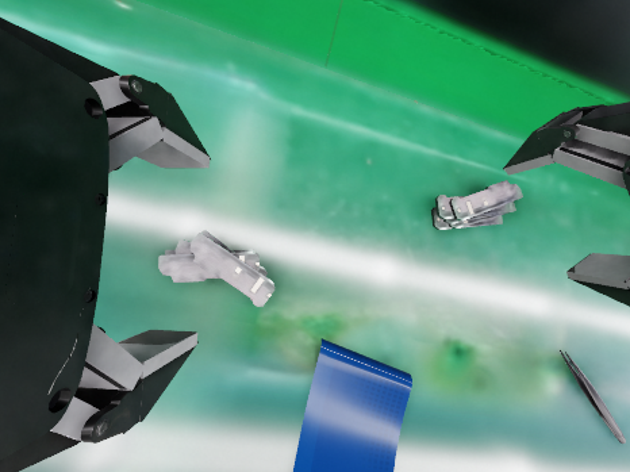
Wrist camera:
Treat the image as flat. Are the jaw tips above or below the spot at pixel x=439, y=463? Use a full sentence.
The jaw tips appear above the spot at pixel x=439, y=463 in the image.
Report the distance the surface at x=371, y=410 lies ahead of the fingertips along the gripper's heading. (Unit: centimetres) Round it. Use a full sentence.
Counting only the direction the gripper points, the surface at x=371, y=410 is ahead of the jaw tips by 10cm.
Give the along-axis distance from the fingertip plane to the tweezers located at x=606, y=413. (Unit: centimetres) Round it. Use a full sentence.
The axial distance from the jaws to the tweezers located at x=606, y=413 is 16cm.
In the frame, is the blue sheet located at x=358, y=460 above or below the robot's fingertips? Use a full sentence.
In the frame, the blue sheet located at x=358, y=460 is below the robot's fingertips.
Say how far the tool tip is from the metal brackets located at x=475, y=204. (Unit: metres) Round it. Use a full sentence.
The gap between the jaw tips and the metal brackets located at x=475, y=204 is about 0.23m.
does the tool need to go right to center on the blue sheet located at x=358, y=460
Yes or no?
Yes.
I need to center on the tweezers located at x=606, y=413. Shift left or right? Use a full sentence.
Relative to my fingers, the tweezers located at x=606, y=413 is on my right.
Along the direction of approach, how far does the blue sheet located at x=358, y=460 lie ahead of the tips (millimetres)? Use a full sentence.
The remaining forward travel before the fingers are even with the blue sheet located at x=358, y=460 is 95mm.
